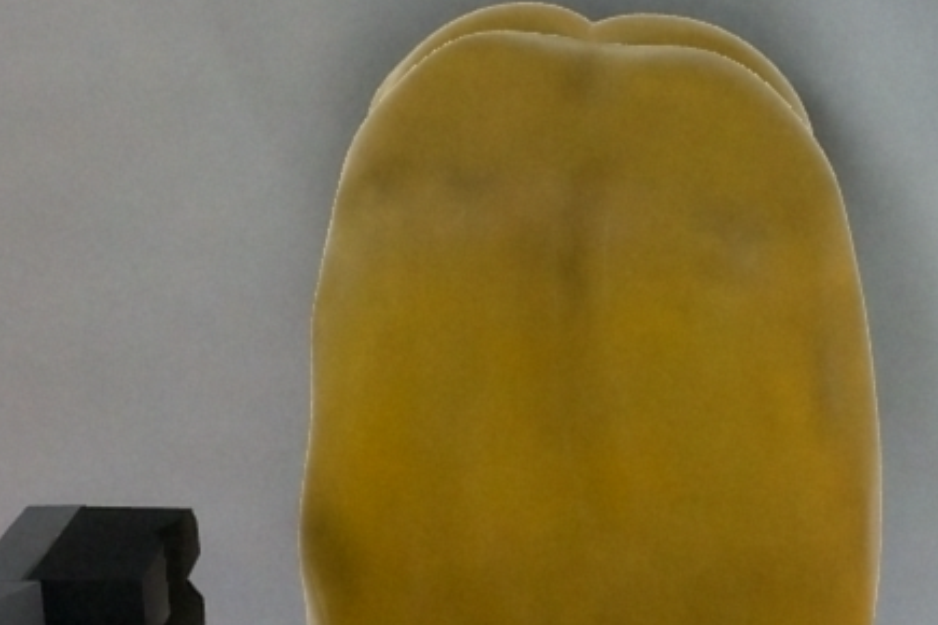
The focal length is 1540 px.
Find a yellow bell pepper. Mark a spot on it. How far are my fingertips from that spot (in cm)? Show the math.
Where the fingertips would meet: at (619, 569), depth ≈ 14.5 cm
Yellow bell pepper: at (680, 526), depth ≈ 15.6 cm
Ahead = object depth - fingertip depth = 15.6 - 14.5 = 1.1 cm
Right of the fingertips ≈ 0.6 cm
Down from the fingertips ≈ -0.2 cm
Total distance = sqrt(ahead^2 + right^2 + down^2) = sqrt(1.1^2 + 0.6^2 + (-0.2)^2) = 1.3 cm
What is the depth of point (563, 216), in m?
0.15
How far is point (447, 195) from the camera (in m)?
0.15
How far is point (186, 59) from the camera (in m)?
0.20
